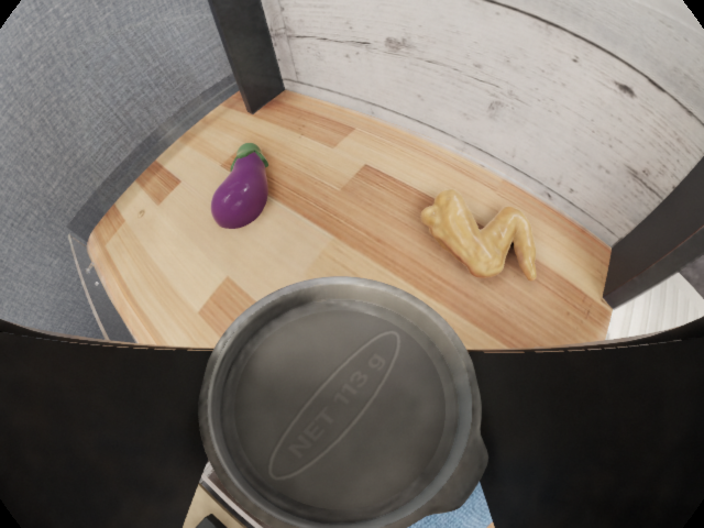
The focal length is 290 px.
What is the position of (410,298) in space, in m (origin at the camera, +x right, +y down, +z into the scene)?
(0.016, 0.009, 0.076)

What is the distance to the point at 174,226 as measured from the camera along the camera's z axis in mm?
194

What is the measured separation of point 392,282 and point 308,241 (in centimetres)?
5.7

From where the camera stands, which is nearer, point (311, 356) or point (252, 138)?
point (311, 356)

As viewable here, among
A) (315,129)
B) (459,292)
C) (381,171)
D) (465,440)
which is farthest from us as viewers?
(315,129)

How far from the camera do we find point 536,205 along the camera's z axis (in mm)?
175

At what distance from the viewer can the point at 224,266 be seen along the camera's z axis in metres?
0.17

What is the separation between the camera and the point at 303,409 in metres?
0.06

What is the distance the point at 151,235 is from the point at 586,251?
0.32 meters

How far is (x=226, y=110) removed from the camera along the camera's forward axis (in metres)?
0.26

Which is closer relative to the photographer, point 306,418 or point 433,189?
point 306,418

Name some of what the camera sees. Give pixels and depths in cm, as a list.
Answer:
- purple eggplant (235, 200): 17.4 cm
- yellow brown chicken wing (482, 254): 14.3 cm

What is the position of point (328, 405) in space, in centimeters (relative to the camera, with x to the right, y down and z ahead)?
(-0.6, 3.4, 6.5)

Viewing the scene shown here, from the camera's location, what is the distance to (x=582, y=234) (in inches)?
6.36

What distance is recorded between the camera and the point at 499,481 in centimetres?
4.4

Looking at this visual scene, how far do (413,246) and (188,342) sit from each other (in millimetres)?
148

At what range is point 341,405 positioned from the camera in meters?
0.07

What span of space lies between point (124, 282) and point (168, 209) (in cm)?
6.9
